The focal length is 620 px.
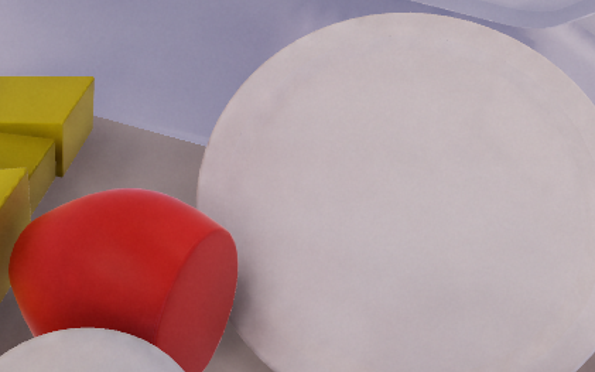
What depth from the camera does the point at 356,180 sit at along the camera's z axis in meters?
0.170

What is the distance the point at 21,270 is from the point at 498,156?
0.407 ft

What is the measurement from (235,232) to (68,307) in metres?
0.058

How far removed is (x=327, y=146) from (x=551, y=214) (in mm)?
60

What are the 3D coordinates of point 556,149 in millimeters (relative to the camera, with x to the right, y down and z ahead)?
(68, -9, 173)

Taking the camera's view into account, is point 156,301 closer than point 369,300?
Yes

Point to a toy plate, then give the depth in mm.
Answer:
[433,224], 166 mm

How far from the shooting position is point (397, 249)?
0.539ft

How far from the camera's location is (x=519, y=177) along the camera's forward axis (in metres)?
0.171

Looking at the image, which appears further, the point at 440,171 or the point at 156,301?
the point at 440,171

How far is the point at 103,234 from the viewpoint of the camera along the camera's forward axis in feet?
0.388

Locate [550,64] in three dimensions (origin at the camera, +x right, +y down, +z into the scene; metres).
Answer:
(0.069, -0.033, 0.180)

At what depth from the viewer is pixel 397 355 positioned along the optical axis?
15.6cm

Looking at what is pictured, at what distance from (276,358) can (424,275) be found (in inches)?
1.72

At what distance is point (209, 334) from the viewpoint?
0.456ft

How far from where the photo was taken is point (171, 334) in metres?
0.120

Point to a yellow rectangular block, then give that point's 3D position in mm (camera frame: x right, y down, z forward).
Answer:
(65, 99), at (-70, -26, 181)

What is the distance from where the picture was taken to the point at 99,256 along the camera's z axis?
116 mm
